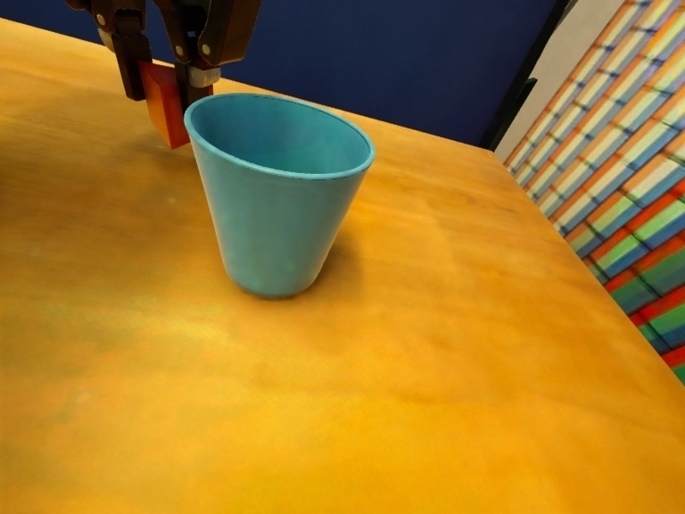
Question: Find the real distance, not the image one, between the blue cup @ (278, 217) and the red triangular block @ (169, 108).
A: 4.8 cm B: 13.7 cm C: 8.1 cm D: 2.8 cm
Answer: B

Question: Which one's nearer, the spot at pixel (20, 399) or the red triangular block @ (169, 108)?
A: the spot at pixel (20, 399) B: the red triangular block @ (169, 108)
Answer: A

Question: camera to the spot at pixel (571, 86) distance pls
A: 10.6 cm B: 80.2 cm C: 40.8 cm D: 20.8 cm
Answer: C

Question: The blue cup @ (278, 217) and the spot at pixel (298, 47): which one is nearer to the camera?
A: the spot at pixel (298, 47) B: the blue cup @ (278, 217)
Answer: B

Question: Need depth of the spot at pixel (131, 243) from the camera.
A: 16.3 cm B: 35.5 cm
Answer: A

